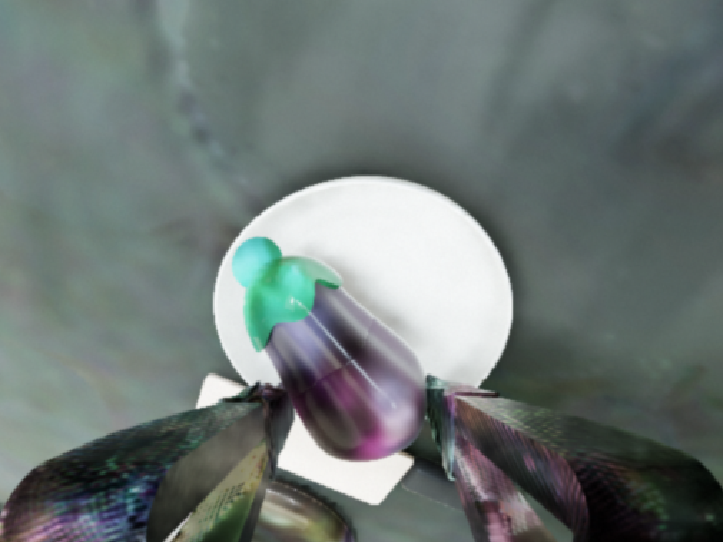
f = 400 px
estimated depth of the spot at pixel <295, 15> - 0.106 m
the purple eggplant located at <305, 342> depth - 0.107 m
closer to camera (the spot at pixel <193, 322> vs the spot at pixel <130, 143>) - The spot at pixel <130, 143>
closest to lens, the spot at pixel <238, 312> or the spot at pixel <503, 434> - The spot at pixel <503, 434>
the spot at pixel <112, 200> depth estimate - 0.136 m
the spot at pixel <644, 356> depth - 0.148 m
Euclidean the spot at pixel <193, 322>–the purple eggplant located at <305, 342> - 0.073 m
